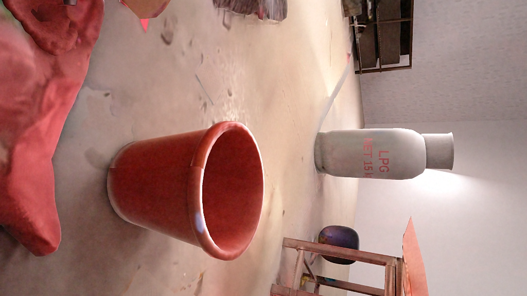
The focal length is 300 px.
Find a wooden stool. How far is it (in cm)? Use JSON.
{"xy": [389, 290], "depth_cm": 104.2}
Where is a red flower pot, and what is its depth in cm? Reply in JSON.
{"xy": [145, 182], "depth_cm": 46.4}
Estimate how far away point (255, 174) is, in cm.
59.2
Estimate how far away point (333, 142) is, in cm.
169.8
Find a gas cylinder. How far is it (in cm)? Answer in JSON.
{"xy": [380, 159], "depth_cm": 158.2}
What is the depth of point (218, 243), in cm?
52.1
